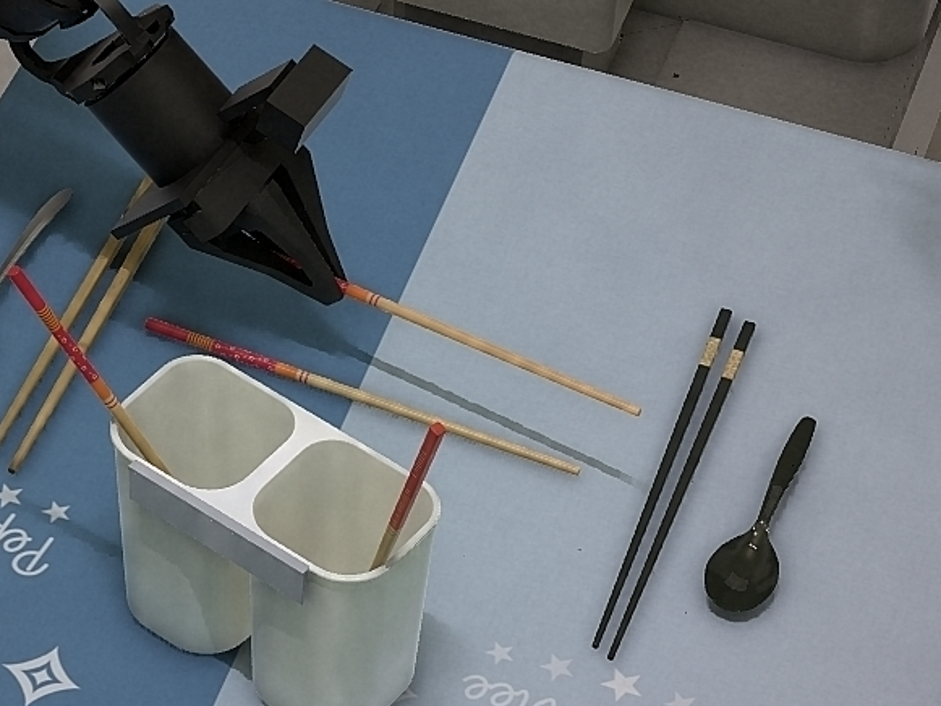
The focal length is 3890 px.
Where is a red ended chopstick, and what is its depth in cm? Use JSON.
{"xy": [491, 350], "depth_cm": 186.9}
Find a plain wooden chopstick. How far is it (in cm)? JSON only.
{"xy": [109, 253], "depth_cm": 198.6}
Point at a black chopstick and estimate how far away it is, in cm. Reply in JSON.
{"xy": [736, 363], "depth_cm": 195.0}
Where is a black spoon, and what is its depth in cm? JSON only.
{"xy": [728, 586], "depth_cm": 185.6}
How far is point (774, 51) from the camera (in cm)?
250.6
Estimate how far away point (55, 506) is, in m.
1.878
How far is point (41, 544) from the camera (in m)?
1.861
